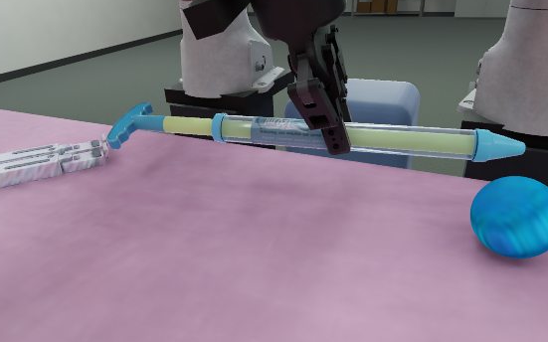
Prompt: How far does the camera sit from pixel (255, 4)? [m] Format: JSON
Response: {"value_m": 0.308}

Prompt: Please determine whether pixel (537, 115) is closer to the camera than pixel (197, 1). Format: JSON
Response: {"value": false}

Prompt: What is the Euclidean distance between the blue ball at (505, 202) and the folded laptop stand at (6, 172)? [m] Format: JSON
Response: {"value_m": 0.503}

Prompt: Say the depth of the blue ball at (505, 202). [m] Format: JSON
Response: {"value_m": 0.287}

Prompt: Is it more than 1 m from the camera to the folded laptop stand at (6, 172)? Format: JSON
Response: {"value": false}

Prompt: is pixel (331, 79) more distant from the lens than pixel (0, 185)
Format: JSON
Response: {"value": false}

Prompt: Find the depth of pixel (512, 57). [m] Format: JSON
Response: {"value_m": 0.476}

